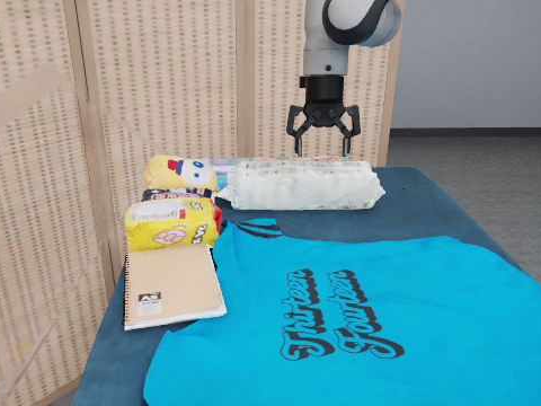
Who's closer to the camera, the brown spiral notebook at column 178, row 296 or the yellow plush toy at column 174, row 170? The brown spiral notebook.
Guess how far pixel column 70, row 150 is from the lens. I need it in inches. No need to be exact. About 52 in.
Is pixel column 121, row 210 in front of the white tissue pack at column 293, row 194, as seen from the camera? No.
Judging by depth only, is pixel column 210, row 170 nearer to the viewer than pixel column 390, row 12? No.
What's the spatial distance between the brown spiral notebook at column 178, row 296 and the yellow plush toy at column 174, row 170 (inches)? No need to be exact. About 15 in.
